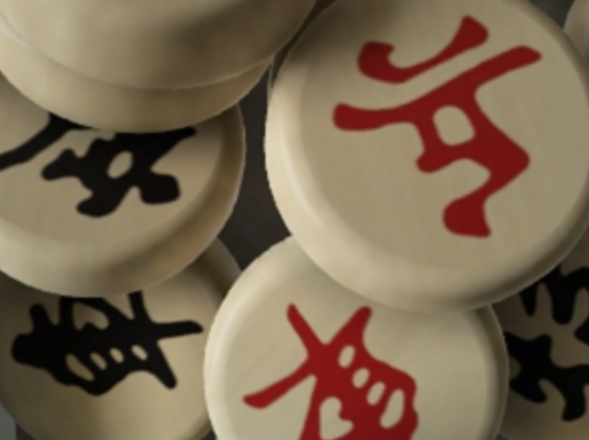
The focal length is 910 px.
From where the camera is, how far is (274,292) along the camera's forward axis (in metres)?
0.131

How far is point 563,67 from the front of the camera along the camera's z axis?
0.120 metres

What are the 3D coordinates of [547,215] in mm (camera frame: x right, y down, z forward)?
(32, 0, 115)

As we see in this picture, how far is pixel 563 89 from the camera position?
4.70 inches

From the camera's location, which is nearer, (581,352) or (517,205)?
(517,205)

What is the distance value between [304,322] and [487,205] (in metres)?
0.033

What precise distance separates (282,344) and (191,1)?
5.1 centimetres

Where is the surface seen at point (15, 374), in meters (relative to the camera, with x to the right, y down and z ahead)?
(-0.046, 0.026, 0.153)

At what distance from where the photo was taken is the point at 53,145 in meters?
0.133

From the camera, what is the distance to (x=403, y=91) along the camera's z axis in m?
0.118

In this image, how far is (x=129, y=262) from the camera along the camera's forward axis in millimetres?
129

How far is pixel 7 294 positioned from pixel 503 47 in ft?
0.288

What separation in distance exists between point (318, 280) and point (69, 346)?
0.156 feet

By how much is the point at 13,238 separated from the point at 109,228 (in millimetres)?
13

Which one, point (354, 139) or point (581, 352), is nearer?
point (354, 139)

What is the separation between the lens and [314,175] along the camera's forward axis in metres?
0.114

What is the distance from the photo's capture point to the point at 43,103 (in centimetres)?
12.9

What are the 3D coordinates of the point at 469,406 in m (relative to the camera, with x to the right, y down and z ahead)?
(0.026, 0.027, 0.132)

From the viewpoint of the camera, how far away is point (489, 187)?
4.54 inches

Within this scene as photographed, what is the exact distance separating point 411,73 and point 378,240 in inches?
0.90
